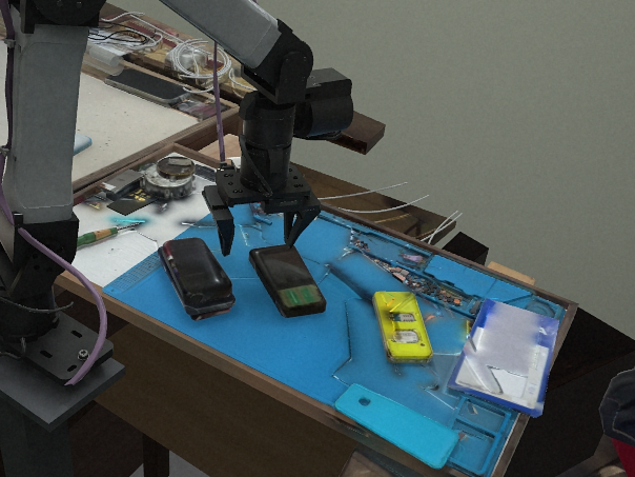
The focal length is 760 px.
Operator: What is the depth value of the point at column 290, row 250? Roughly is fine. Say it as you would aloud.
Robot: one hundred three centimetres
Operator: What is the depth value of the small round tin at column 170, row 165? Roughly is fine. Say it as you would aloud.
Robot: one hundred fifteen centimetres
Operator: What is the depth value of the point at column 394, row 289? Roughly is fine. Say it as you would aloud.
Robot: one hundred centimetres
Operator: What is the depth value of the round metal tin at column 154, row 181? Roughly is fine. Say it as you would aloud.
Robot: one hundred thirteen centimetres
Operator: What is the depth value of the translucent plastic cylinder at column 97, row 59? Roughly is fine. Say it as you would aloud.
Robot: one hundred forty-four centimetres
